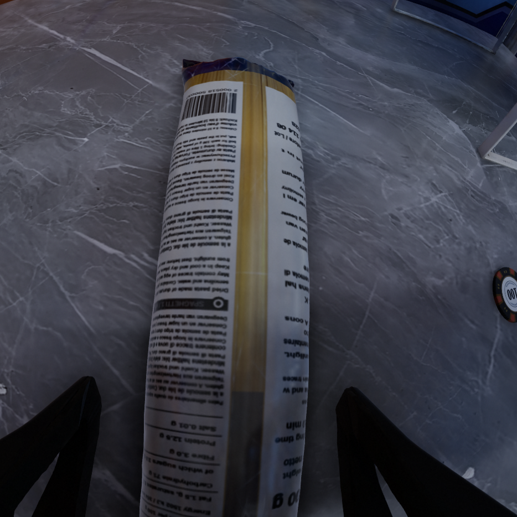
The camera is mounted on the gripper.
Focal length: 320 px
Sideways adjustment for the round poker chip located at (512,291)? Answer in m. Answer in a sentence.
Laterally, the round poker chip located at (512,291) lies away from the gripper tips by 0.188 m to the right.
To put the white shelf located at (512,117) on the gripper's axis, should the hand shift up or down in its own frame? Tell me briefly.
Go up.
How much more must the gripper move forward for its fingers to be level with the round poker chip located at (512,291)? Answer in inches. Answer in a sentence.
Only counting the approach direction, the round poker chip located at (512,291) is forward of the fingertip plane by 2.5 in.
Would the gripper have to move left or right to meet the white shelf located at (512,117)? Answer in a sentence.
Relative to the gripper, the white shelf located at (512,117) is on the right.
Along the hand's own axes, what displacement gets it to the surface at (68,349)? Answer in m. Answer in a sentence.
Go 0.072 m to the left, 0.012 m down and 0.031 m forward.
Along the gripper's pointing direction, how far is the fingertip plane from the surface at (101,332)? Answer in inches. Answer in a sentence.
The forward offset of the surface at (101,332) from the gripper's fingertips along the approach axis is 1.5 in.
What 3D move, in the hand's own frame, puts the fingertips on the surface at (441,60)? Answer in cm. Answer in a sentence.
It's 24.6 cm to the right, 16.2 cm up and 28.3 cm forward.
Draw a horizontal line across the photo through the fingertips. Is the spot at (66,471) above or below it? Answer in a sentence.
The spot at (66,471) appears below the fingertips in the photo.
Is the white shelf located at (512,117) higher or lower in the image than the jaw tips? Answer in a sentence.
The white shelf located at (512,117) is higher in the image.
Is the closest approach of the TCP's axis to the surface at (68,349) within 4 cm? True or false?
False
